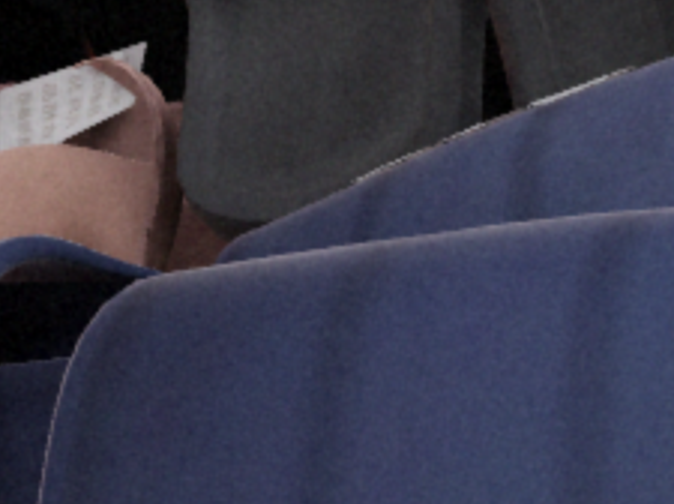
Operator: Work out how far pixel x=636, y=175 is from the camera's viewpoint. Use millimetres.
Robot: 217
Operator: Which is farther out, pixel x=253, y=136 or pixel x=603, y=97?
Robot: pixel x=253, y=136
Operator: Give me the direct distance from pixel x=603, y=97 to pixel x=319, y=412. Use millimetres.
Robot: 109
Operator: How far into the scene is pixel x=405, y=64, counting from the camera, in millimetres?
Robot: 371
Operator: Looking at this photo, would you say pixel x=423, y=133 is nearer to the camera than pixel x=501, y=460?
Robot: no
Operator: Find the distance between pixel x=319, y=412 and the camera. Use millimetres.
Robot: 152
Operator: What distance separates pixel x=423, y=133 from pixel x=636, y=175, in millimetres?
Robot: 139
